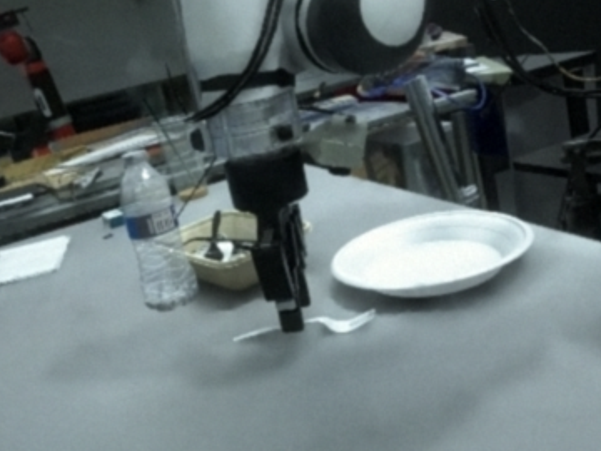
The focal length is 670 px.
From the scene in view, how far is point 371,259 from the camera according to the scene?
0.828 metres

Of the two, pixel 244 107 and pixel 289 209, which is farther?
pixel 289 209

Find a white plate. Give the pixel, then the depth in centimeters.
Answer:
[388, 251], 84.5 centimeters

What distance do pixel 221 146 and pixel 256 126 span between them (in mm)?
40

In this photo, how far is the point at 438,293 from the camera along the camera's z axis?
0.702m

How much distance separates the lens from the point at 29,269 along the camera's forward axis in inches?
43.61

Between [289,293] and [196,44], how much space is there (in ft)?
0.779

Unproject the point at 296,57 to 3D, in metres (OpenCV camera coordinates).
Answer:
(-0.004, -0.155, 0.604)

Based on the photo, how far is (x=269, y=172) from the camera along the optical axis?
1.968 feet

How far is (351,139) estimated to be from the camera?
583mm

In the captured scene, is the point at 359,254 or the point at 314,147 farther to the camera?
the point at 359,254

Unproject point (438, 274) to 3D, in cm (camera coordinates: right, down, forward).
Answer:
(15.0, 5.3, 75.1)

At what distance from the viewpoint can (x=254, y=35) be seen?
1.842 feet

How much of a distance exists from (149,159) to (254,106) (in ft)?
3.828

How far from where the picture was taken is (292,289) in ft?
2.014

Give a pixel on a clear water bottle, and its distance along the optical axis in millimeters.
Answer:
(162, 234), 782 millimeters

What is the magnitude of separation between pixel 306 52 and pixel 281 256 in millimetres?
181

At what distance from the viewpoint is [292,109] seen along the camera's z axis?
60.0 centimetres

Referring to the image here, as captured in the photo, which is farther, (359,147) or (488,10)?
(488,10)
